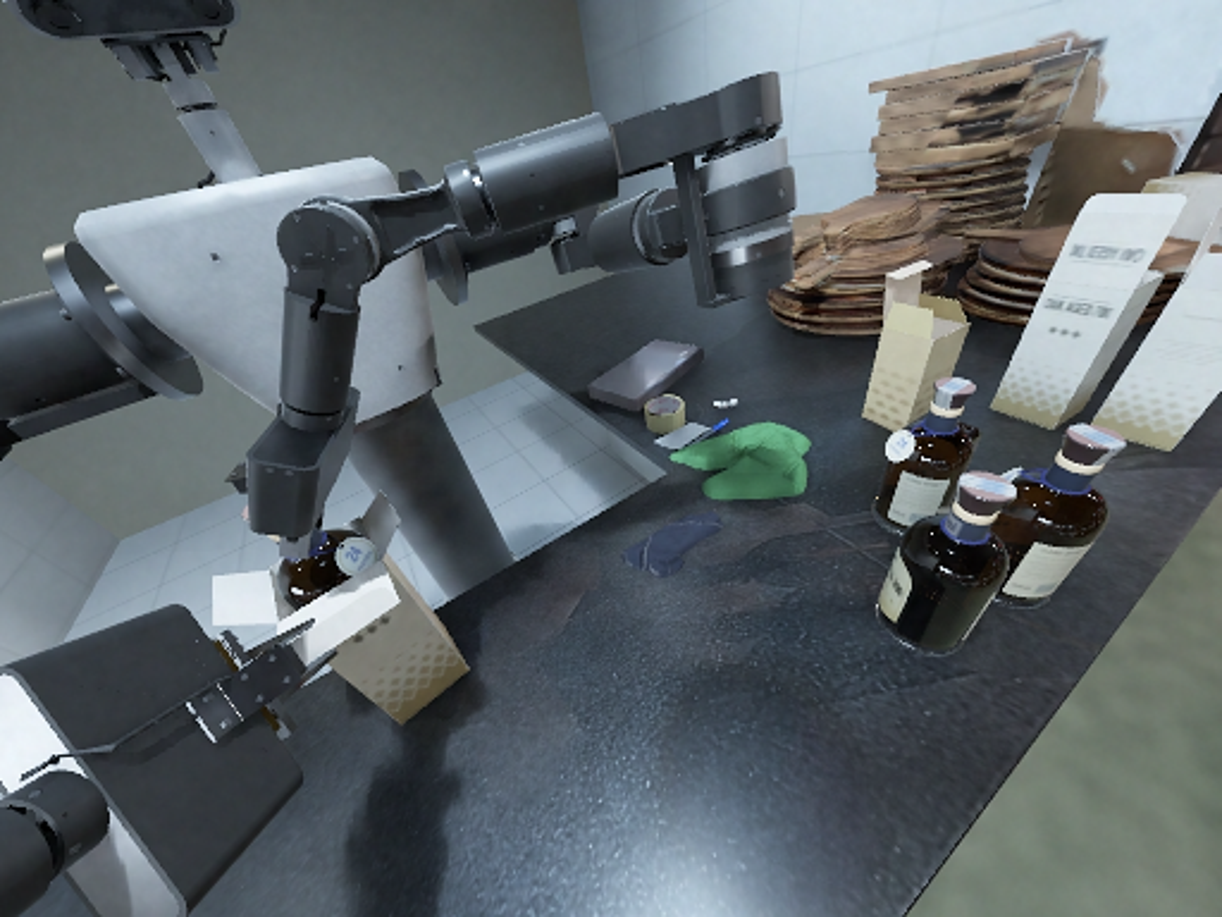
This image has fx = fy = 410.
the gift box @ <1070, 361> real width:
16 cm
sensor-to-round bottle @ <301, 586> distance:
41 cm
